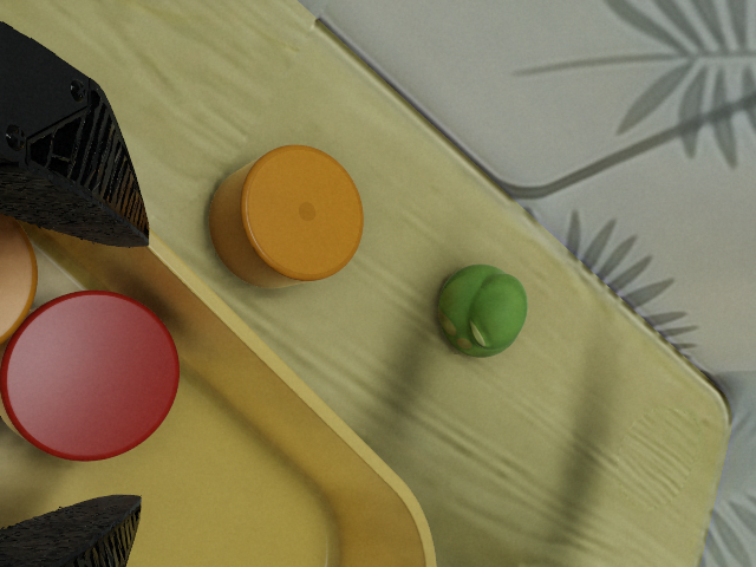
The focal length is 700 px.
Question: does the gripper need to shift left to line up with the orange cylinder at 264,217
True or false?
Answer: False

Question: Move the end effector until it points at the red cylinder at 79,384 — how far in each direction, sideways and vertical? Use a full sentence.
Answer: To center the red cylinder at 79,384 on the tool axis, the gripper moves 2.9 centimetres left and 0.5 centimetres down.

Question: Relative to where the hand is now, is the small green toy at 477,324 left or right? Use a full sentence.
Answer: With respect to the fingers, the small green toy at 477,324 is located on the right.

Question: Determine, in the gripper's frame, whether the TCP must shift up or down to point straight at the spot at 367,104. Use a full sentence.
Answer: In the gripper's own frame, pointing straight at the spot at 367,104 requires the gripper to move up.

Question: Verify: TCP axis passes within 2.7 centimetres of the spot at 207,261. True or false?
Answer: False

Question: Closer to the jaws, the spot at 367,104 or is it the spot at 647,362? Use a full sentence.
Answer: In the comparison of the spot at 367,104 and the spot at 647,362, the gripper's nearest is the spot at 367,104.

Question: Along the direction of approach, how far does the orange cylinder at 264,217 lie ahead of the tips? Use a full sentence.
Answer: Looking down the gripper's axis, the fingertips are behind the orange cylinder at 264,217 by 6.1 centimetres.

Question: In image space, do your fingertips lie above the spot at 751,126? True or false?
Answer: False.

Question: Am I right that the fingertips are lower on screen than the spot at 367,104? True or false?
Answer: True.

